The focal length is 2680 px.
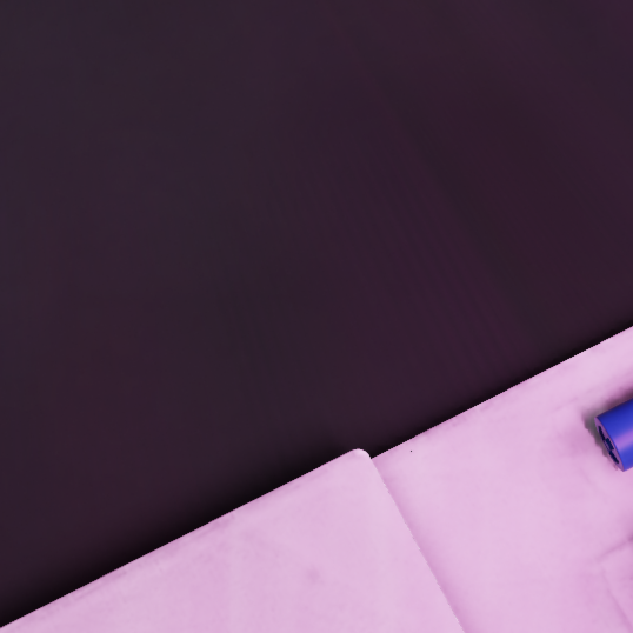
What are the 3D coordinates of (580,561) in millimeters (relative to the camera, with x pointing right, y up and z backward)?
(59, -55, -604)

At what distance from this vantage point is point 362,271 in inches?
25.77

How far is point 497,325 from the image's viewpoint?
25.27 inches

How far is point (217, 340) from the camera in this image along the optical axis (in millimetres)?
652

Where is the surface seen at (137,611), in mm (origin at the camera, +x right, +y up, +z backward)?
(-40, -65, -601)

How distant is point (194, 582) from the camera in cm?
60.2

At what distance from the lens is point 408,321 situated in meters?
0.65

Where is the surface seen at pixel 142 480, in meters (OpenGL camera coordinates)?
(-0.041, -0.039, -0.638)

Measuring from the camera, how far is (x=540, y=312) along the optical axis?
64.1 centimetres

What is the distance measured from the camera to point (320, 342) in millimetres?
647

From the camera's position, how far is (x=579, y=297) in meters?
0.64

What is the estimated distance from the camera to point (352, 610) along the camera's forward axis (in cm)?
59.3
